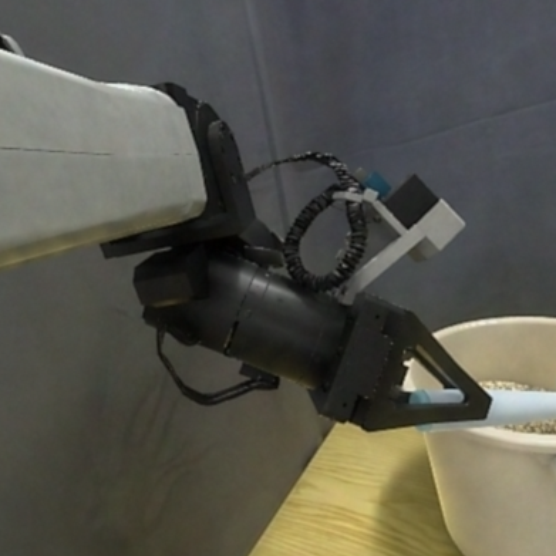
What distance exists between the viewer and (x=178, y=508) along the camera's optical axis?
38.1 cm

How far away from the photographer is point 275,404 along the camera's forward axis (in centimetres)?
50.6

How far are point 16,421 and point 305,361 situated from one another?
7.87 inches

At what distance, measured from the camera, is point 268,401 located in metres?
0.492

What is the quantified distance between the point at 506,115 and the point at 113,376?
50.3 cm

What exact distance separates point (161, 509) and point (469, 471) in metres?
0.266

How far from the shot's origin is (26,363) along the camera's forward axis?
0.283 metres

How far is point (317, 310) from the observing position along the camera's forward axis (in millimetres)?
223

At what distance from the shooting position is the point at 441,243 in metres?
0.234

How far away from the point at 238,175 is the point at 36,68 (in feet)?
0.387

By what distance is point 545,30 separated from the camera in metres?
0.424

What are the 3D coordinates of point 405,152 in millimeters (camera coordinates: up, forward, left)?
(169, 537, -176)

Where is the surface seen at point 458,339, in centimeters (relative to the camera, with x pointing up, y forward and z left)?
(-7.2, 46.3, -21.4)

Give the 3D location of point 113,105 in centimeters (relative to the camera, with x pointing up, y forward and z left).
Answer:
(5.6, 13.6, 5.3)

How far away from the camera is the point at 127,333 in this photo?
340mm

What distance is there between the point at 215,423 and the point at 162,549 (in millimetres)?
111

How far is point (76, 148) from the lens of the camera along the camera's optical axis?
0.379 ft
